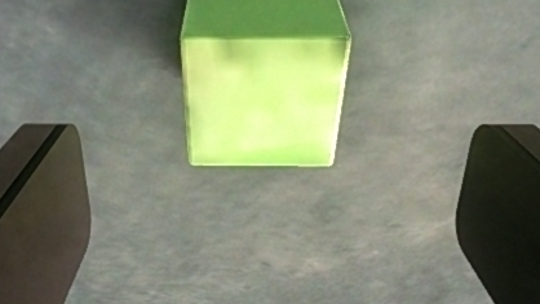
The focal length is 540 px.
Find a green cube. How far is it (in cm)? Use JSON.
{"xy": [248, 25], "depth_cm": 11.2}
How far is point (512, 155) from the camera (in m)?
0.071
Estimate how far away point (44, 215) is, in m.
0.068
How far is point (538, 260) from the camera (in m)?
0.065
